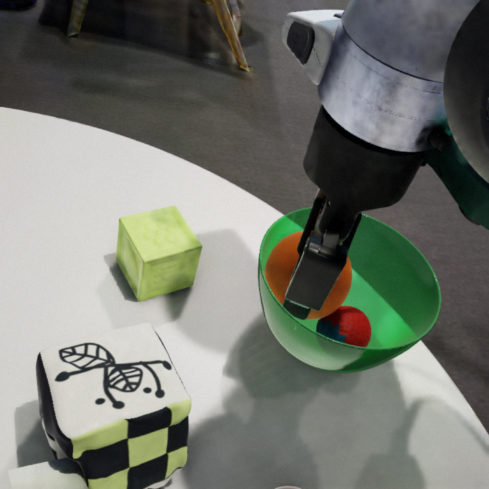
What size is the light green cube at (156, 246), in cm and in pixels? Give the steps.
Real span ≈ 7.5 cm
Opposite edges: (146, 211), (171, 292)
Span in the image = √((171 - 146)² + (292 - 211)²) = 85 px
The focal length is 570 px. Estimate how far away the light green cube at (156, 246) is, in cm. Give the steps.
Depth = focal length · real span / span in the image = 570 · 7.5 / 85 = 50.3 cm
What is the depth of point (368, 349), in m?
0.409
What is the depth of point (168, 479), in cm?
37.9
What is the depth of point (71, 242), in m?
0.531
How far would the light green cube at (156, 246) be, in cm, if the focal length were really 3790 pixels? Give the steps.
Depth = focal length · real span / span in the image = 3790 · 7.5 / 85 = 334.4 cm
